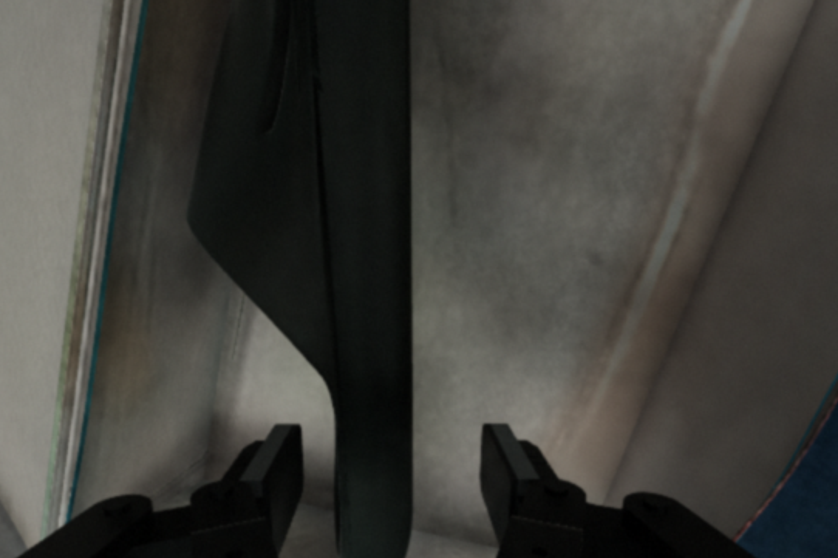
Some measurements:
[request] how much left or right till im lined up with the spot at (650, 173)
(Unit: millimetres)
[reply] 104 right
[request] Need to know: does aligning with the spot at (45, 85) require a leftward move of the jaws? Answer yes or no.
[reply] yes
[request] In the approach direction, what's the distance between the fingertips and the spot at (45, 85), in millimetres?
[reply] 32
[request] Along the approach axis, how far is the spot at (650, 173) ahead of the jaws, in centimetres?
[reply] 8.1
